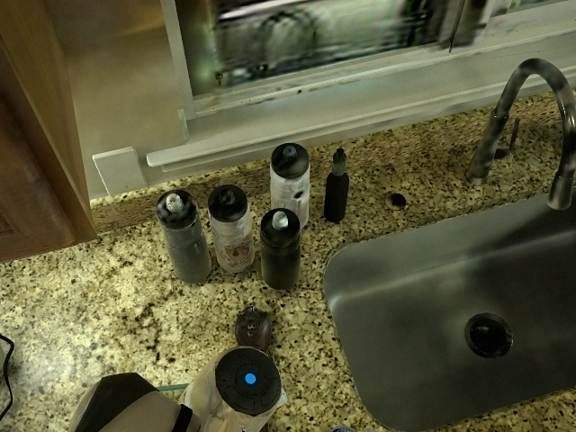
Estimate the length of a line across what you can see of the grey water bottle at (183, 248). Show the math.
Physical size: about 7.0 cm
Opposite edges: (168, 253), (206, 242)
Apparent size = sqrt((206 - 168)^2 + (253 - 242)^2) = 40 px
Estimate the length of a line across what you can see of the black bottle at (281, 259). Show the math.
Physical size: about 7.0 cm
Opposite edges: (261, 261), (300, 259)
Apparent size = sqrt((300 - 261)^2 + (261 - 259)^2) = 39 px
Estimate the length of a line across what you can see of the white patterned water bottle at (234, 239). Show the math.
Physical size: about 7.1 cm
Opposite edges: (213, 242), (252, 237)
Apparent size = sqrt((252 - 213)^2 + (242 - 237)^2) = 39 px
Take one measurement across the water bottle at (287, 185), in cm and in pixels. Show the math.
Physical size: about 7.0 cm
Opposite edges: (270, 185), (309, 186)
Apparent size = sqrt((309 - 270)^2 + (186 - 185)^2) = 39 px
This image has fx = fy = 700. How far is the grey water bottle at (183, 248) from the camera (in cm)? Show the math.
Distance from the camera = focal length * physical size / apparent size = 700 * 7.0 / 40 = 122.5 cm
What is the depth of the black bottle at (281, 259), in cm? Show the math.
Distance from the camera = focal length * physical size / apparent size = 700 * 7.0 / 39 = 125.6 cm
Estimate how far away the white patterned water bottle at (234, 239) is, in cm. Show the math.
Distance from the camera = focal length * physical size / apparent size = 700 * 7.1 / 39 = 127.4 cm
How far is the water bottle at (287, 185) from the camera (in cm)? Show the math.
Distance from the camera = focal length * physical size / apparent size = 700 * 7.0 / 39 = 125.6 cm
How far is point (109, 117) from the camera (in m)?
1.140
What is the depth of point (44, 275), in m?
1.347
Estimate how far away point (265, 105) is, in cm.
130.2
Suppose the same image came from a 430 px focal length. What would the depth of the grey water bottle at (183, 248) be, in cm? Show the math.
Distance from the camera = focal length * physical size / apparent size = 430 * 7.0 / 40 = 75.2 cm
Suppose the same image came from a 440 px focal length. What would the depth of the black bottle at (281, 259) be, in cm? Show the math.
Distance from the camera = focal length * physical size / apparent size = 440 * 7.0 / 39 = 79.0 cm
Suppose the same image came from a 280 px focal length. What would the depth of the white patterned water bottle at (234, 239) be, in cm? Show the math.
Distance from the camera = focal length * physical size / apparent size = 280 * 7.1 / 39 = 51.0 cm
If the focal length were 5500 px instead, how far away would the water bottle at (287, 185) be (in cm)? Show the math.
Distance from the camera = focal length * physical size / apparent size = 5500 * 7.0 / 39 = 987.2 cm
